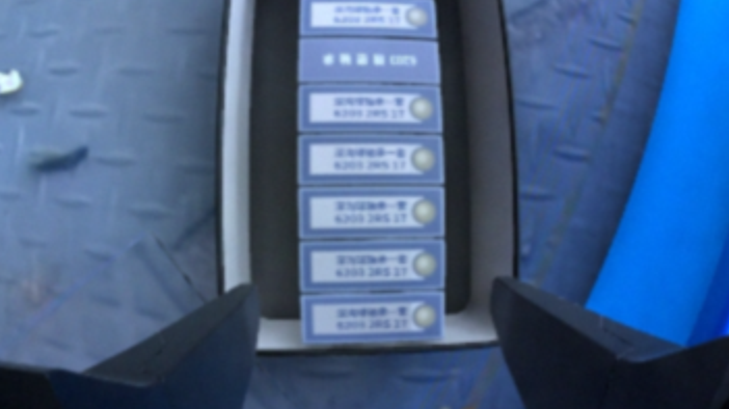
1. the small box seen at <368, 254> broader than 3.9cm
Answer yes or no.
no
2. What is the true length of the small box seen at <368, 254>, not its size in pixels? Give it in centimeters.
4.5cm
